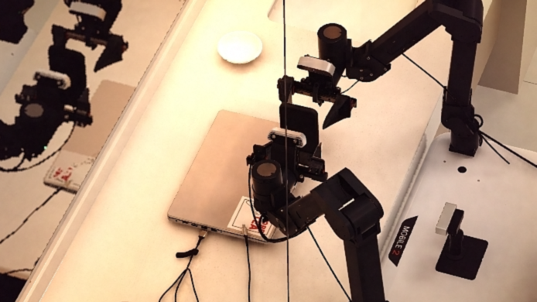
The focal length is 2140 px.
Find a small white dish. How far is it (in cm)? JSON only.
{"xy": [246, 44], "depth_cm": 476.8}
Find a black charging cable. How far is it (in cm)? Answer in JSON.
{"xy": [203, 235], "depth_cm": 438.6}
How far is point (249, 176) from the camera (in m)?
4.308
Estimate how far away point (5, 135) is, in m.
3.523
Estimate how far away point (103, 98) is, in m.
3.943
